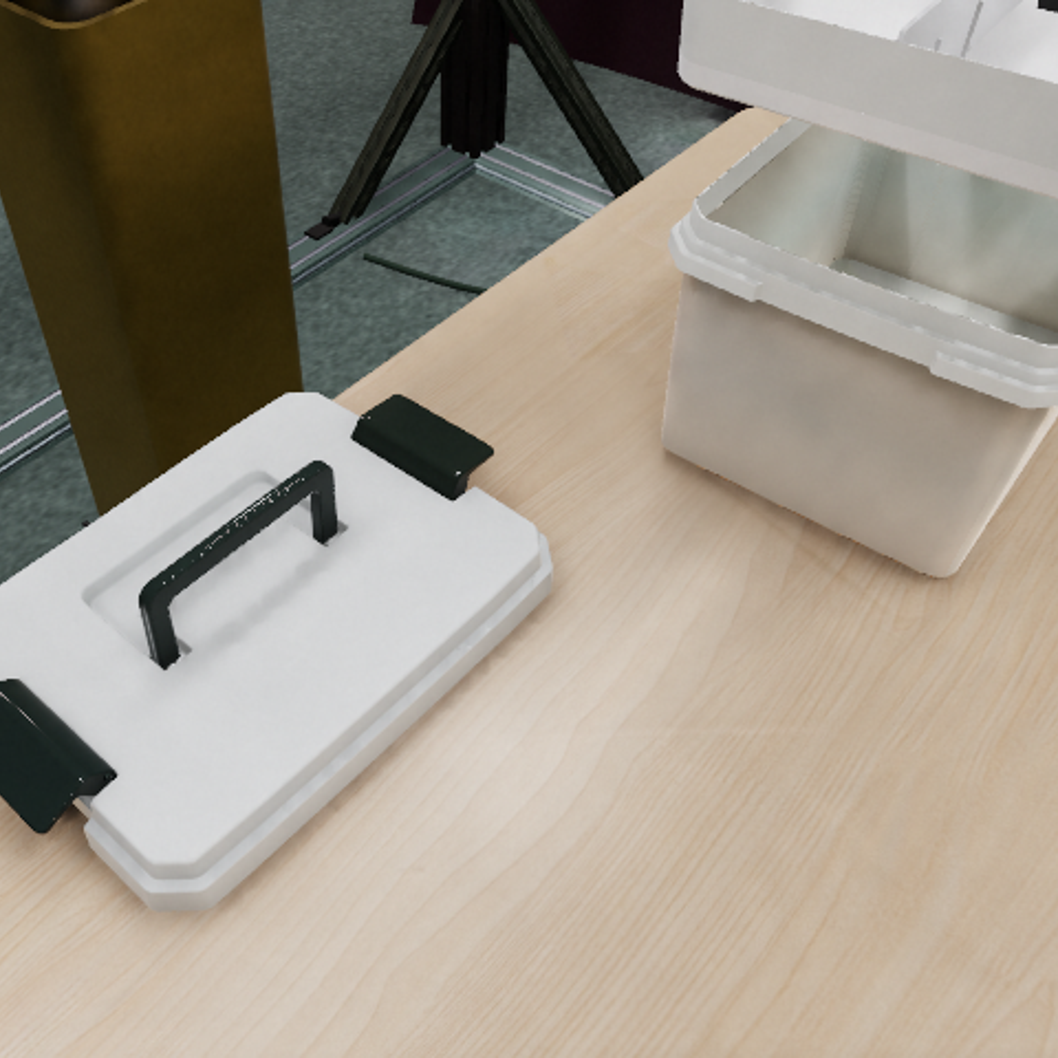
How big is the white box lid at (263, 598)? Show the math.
Actual size ≈ 26.4 cm
Opposite edges: (21, 817), (457, 425)
Size in the image = sqrt((457 - 21)^2 + (817 - 425)^2) = 586 px
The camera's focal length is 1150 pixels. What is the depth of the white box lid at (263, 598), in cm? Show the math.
Distance from the camera = focal length * actual size / size in the image = 1150 * 26.4 / 586 = 51.8 cm
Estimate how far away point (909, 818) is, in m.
0.447
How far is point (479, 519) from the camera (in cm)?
52.9
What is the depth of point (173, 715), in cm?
46.3
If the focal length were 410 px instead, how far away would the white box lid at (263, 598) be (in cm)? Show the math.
Distance from the camera = focal length * actual size / size in the image = 410 * 26.4 / 586 = 18.5 cm
